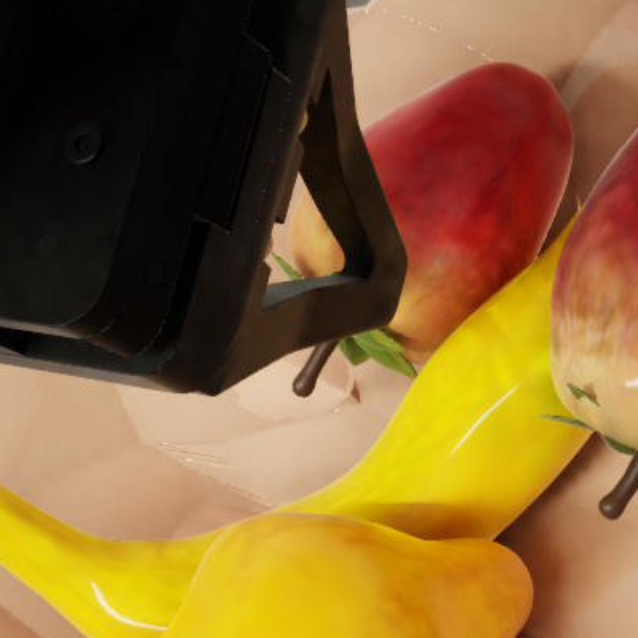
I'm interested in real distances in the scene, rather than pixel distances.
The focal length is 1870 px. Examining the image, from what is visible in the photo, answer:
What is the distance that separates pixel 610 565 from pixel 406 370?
2.60 inches

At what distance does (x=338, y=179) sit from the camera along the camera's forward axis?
29.8 cm

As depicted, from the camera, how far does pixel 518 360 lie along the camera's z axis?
37.5cm

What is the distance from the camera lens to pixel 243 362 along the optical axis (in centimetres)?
26.5

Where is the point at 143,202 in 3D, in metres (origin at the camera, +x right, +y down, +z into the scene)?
(-0.022, -0.015, 0.234)

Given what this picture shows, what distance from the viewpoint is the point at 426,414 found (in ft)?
1.25

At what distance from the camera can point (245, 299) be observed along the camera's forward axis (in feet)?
0.85

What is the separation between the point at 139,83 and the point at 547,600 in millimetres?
177

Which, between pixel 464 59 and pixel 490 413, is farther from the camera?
pixel 464 59

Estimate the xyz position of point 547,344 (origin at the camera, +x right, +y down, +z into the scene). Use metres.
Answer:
(0.046, 0.005, 0.374)

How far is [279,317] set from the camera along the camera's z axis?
0.913 ft

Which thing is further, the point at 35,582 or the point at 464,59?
the point at 464,59

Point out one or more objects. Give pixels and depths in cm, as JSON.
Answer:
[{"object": "large yellow fruit", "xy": [322, 605], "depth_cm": 32.4}]

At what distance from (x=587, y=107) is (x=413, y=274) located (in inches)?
2.86

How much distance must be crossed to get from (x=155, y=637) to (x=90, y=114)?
0.531 feet

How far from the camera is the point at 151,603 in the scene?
0.38m

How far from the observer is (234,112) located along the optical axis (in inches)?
9.72

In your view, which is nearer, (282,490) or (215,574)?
(215,574)
